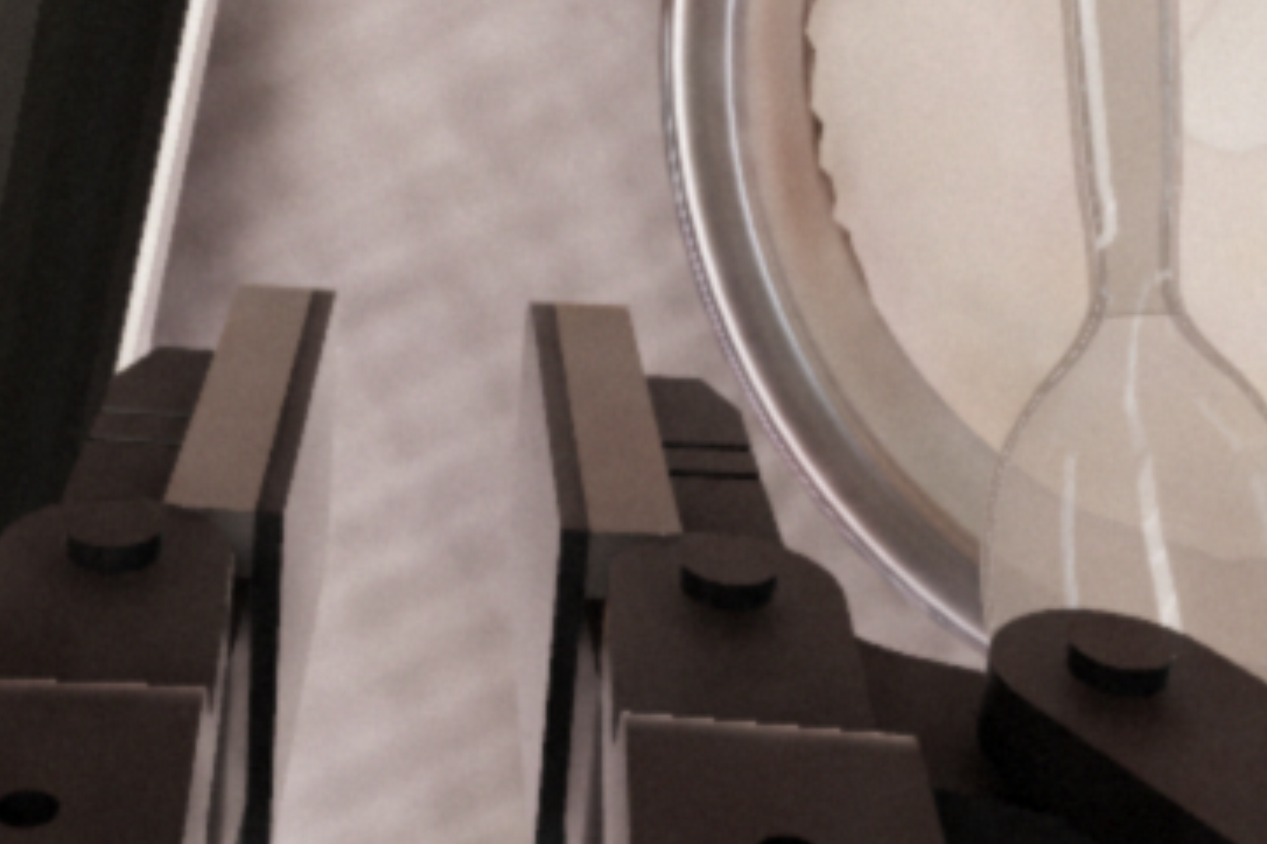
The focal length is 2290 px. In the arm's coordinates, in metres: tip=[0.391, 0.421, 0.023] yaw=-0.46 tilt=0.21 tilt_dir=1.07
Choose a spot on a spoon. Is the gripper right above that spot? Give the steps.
Spoon: at (1223, 541)
Spot straight below the gripper: (425, 249)
Gap right in the picture ≈ 0.074 m
Gap up in the picture ≈ -0.016 m
Picture right, in the arm's axes = (cos(yaw), sin(yaw)) = (cos(-0.46), sin(-0.46)) = (0.896, -0.444)
Picture up, in the arm's axes = (-sin(yaw), cos(yaw)) = (0.444, 0.896)
Move = gap right · picture right + gap up · picture up = 0.074 · (0.896, -0.444) + (-0.016) · (0.444, 0.896) = (0.059, -0.047) m
New position = tip + move = (0.391, 0.421) + (0.059, -0.047) = (0.450, 0.374) m
Distance to move = √(0.059² + (-0.047)²) = 0.075 m
Lined up (within 0.02 m)? 0.075 ≥ 0.02, so no
